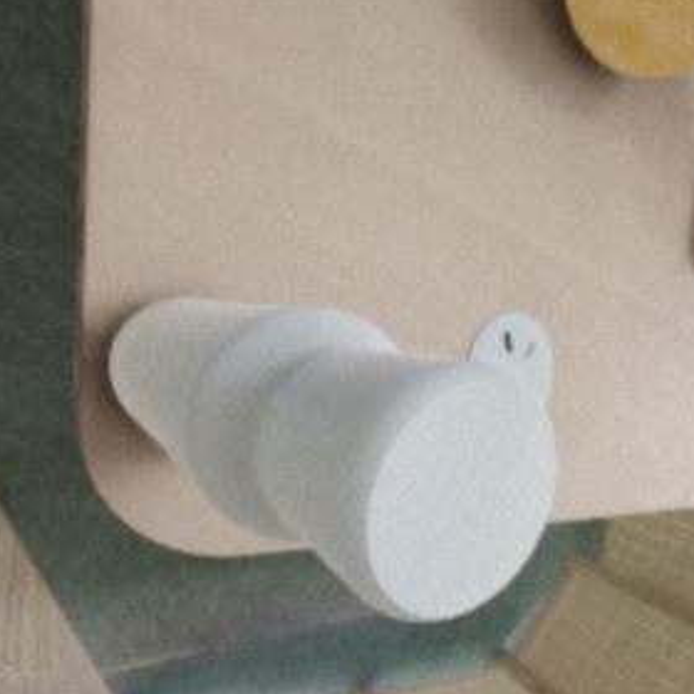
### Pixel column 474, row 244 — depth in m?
0.248

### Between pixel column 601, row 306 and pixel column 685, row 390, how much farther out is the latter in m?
0.065

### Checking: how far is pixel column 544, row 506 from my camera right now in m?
0.061

